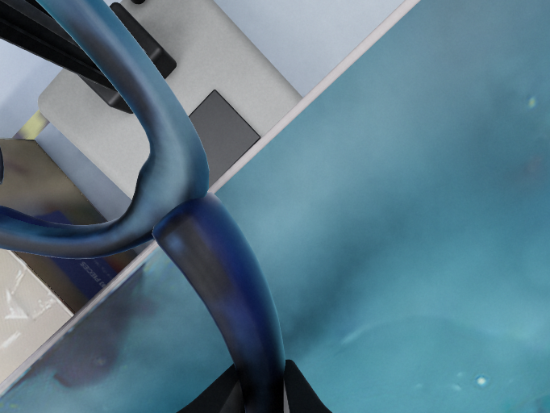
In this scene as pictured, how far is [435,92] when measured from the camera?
130 millimetres

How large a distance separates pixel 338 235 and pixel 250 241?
44mm

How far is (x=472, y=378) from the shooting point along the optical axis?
0.148 meters

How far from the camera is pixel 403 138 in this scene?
0.436 feet

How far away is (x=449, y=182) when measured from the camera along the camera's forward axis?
0.135 m

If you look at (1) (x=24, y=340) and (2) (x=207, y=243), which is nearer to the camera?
(2) (x=207, y=243)

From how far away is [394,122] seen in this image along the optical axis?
0.132m

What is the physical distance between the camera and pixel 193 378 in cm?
15.1

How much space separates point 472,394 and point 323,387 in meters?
0.080

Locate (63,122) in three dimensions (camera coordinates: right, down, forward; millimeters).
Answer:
(-485, -193, 667)

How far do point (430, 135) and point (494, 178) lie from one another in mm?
38

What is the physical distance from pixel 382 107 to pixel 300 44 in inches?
31.89

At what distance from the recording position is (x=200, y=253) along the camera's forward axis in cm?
6.7

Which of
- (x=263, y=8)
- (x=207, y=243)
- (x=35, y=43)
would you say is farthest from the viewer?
(x=263, y=8)

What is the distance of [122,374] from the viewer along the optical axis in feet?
0.499

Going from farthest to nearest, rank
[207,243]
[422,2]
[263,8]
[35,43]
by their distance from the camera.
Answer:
[263,8] > [35,43] > [422,2] > [207,243]

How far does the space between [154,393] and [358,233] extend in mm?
138

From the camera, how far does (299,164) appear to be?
0.136 m

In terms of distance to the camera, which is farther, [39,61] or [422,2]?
[39,61]

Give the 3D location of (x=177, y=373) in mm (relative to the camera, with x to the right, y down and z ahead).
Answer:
(-51, 88, 151)

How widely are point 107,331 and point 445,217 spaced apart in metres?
0.181

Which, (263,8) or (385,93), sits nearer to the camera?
(385,93)

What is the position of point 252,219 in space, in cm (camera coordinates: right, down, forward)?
(-1.1, 0.7, 14.0)
